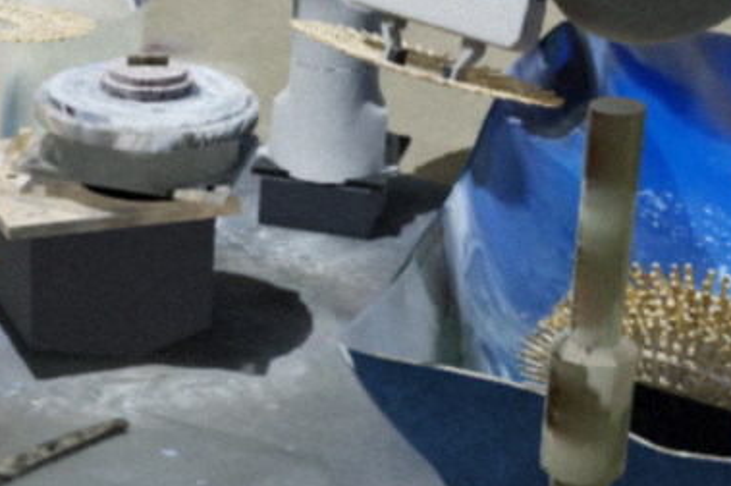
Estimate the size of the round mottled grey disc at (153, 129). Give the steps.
Physical span ≈ 23.9 cm
Edges: (35, 99), (252, 155)
Span in pixels = sqrt((252 - 35)^2 + (155 - 99)^2) = 224 px
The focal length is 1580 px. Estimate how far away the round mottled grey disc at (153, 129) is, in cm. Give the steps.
Depth = focal length * physical span / span in pixels = 1580 * 23.9 / 224 = 168.6 cm
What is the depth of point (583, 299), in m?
1.00
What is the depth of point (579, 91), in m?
1.83
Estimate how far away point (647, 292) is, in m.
1.29
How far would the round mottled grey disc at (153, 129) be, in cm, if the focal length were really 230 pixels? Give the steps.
Depth = focal length * physical span / span in pixels = 230 * 23.9 / 224 = 24.5 cm
